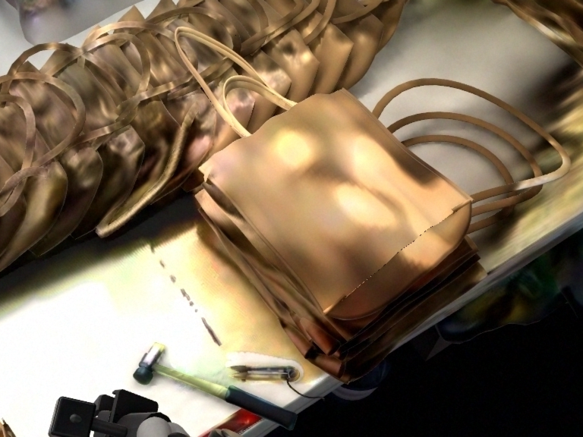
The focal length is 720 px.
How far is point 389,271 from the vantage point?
1.06 meters

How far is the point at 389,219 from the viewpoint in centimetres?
107.6

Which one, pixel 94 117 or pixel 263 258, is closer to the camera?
pixel 263 258

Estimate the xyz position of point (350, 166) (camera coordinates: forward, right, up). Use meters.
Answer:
(1.123, 0.091, 0.081)

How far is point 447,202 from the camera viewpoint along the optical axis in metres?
1.07

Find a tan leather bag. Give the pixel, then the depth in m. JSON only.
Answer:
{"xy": [362, 212], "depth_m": 1.084}

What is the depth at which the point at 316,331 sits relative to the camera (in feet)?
3.66

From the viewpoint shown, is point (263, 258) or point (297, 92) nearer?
point (263, 258)

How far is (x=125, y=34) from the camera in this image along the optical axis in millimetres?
1360

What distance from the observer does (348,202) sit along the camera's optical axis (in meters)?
1.10

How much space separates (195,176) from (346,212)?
36.7 centimetres

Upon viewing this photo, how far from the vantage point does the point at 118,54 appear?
4.447ft

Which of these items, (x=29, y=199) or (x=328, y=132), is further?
(x=29, y=199)

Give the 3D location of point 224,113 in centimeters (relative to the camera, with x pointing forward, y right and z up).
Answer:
(122.4, -11.4, 17.9)

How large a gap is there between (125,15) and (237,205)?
524 millimetres

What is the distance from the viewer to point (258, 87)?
1262 millimetres

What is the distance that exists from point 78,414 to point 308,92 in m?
0.80

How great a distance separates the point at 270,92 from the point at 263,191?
0.665 ft
